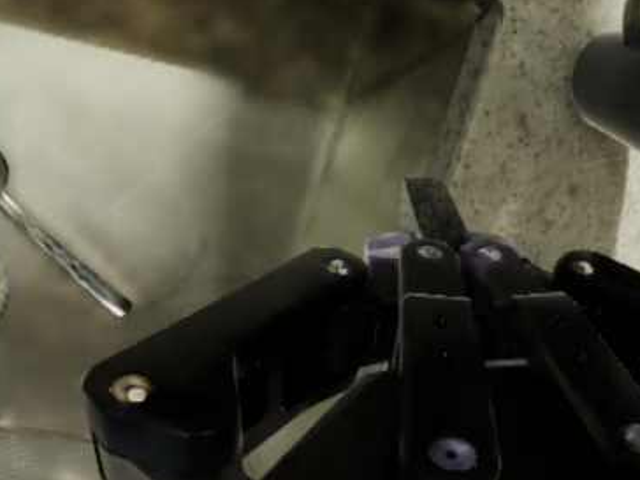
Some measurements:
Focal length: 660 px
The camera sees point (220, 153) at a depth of 0.450m.
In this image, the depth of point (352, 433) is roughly 0.087m.
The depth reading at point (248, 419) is 0.113m.
